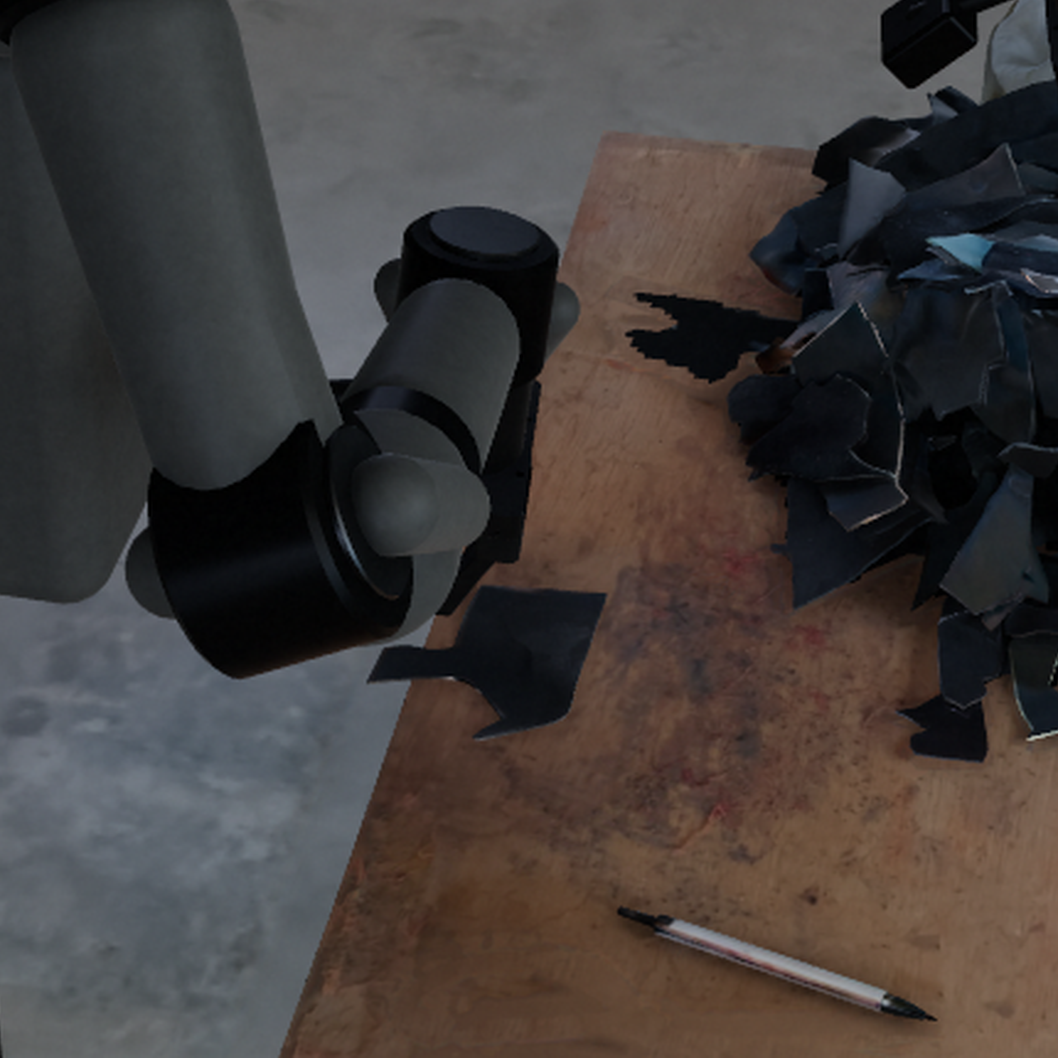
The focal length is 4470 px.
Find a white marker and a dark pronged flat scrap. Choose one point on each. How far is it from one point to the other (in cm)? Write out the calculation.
White marker: pixel (783, 965), depth ≈ 190.0 cm
Dark pronged flat scrap: pixel (505, 626), depth ≈ 208.4 cm
Gap in the image plane ≈ 18.8 cm
Depth gap = 208.4 − 190.0 = 18.4 cm
Straight-line distance = √(gap in the image plane² + depth gap²) = √(18.8² + 18.4²) = 26.3 cm
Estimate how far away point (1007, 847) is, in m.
1.98
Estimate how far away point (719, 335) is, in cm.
227.6
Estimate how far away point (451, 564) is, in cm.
162.4
